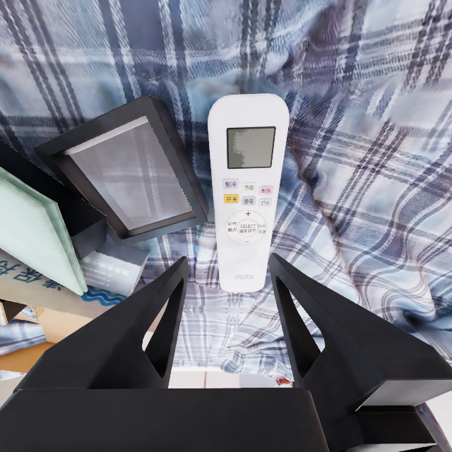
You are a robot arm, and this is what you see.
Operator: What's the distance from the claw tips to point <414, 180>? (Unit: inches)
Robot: approx. 5.5 in
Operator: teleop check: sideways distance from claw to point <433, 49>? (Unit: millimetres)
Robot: right by 97 mm
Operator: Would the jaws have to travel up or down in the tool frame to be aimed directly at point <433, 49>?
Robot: up
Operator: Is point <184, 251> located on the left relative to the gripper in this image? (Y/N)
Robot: Y
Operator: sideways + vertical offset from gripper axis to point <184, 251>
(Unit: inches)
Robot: left by 1.6 in; down by 0.6 in
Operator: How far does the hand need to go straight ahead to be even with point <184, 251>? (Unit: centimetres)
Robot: approx. 2.7 cm
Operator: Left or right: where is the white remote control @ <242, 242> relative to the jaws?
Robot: right
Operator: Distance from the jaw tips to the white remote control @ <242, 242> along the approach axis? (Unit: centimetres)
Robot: approx. 1.1 cm
